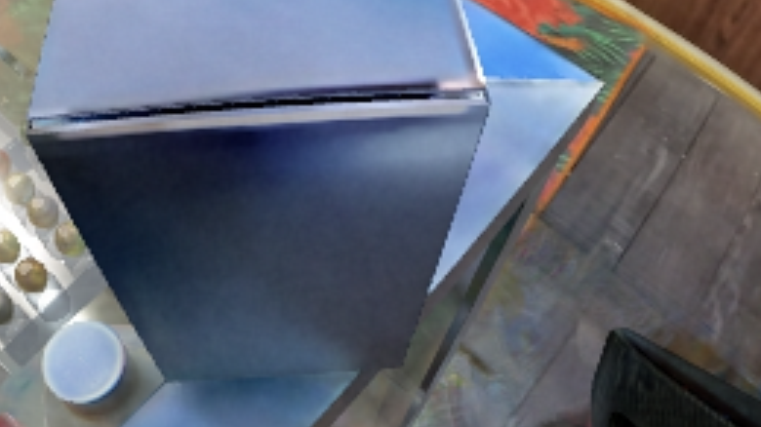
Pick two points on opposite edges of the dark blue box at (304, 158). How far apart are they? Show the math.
Real size ≈ 5.8 cm
Edge pixels: (47, 173), (476, 148)
Apparent size = √((476 - 47)² + (173 - 148)²) = 430 px
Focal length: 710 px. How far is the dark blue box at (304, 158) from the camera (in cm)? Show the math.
Depth = focal length × real size / apparent size = 710 × 5.8 / 430 = 9.6 cm
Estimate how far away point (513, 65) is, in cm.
22.1
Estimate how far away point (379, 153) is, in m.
0.09
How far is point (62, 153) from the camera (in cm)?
8.8
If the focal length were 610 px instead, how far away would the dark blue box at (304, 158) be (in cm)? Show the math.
Depth = focal length × real size / apparent size = 610 × 5.8 / 430 = 8.2 cm
